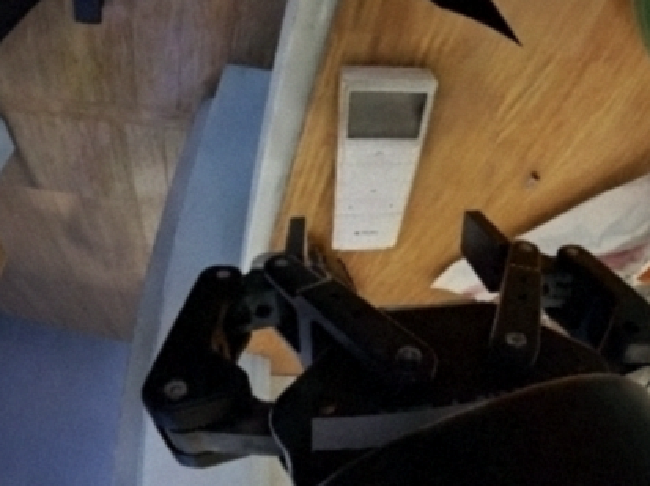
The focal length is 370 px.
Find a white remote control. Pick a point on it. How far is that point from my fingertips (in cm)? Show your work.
Where the fingertips would meet: pixel (384, 225), depth ≈ 17.0 cm
White remote control: pixel (359, 219), depth ≈ 22.2 cm
Forward = object depth - fingertip depth = 22.2 - 17.0 = 5.2 cm
Right of the fingertips ≈ -0.5 cm
Down from the fingertips ≈ -0.1 cm
Straight-line distance = √(forward² + right² + down²) = √(5.2² + (-0.5)² + (-0.1)²) = 5.2 cm
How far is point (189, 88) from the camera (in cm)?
96.8
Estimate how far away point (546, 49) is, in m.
0.147
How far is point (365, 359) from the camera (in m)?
0.074
